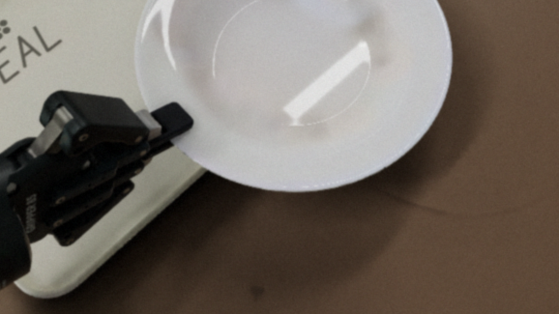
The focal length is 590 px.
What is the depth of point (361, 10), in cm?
45.7
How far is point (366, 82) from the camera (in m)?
0.43
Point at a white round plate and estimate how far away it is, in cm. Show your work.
Location: (244, 27)
Endpoints: (134, 56), (451, 56)
Span in the image = 451 - 134 = 317 px
Real span ~ 22.4 cm
Distance from the camera = focal length * real span / span in the image = 590 * 22.4 / 317 = 41.7 cm
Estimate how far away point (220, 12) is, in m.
0.45
